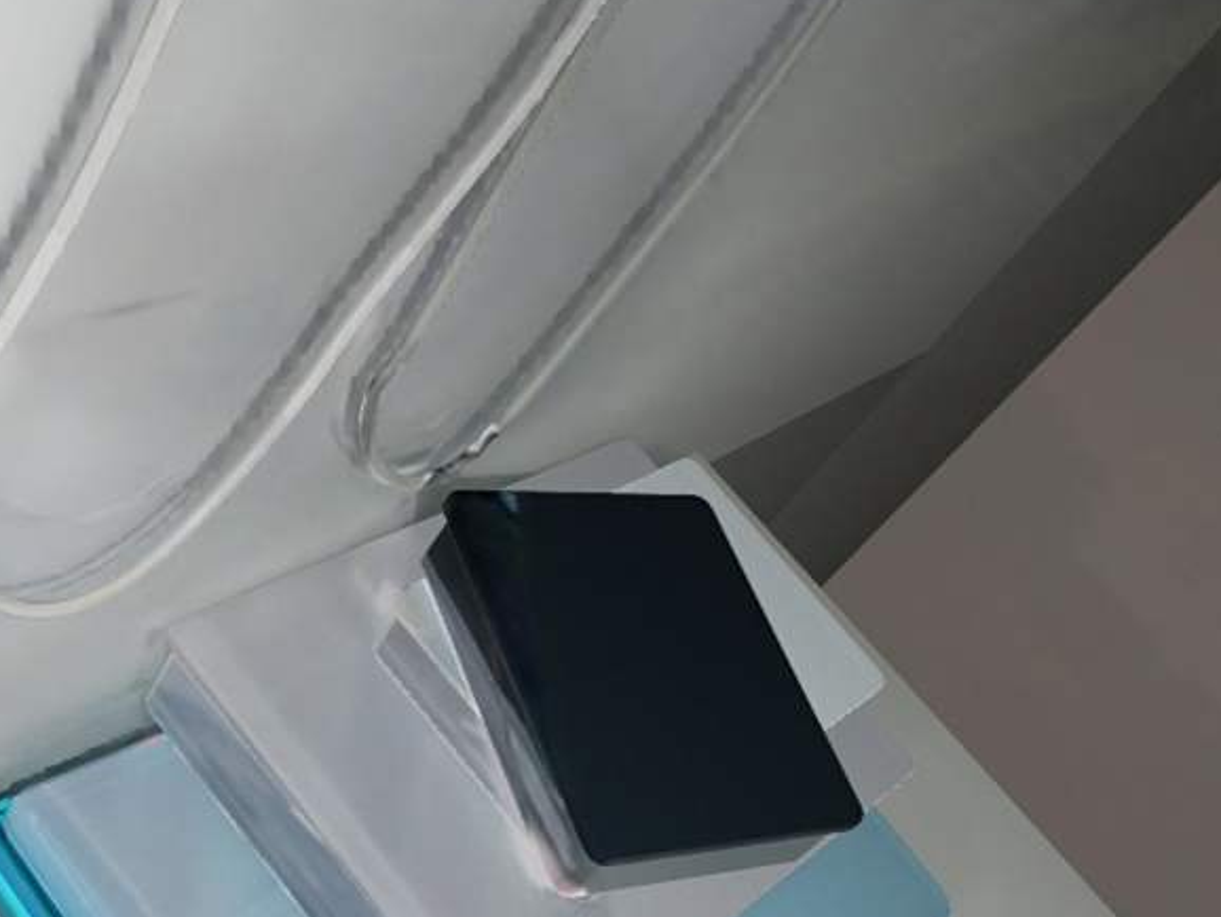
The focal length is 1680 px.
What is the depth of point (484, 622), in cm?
42.6
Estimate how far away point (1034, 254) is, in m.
0.879
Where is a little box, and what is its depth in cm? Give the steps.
Location: (546, 628)
Edge pixels: (562, 492), (717, 874)
Size in the image = √((717 − 562)² + (874 − 492)²) = 412 px
Real size ≈ 11.1 cm
Distance from the camera = focal length × real size ÷ size in the image = 1680 × 11.1 ÷ 412 = 45.3 cm
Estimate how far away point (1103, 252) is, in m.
1.043
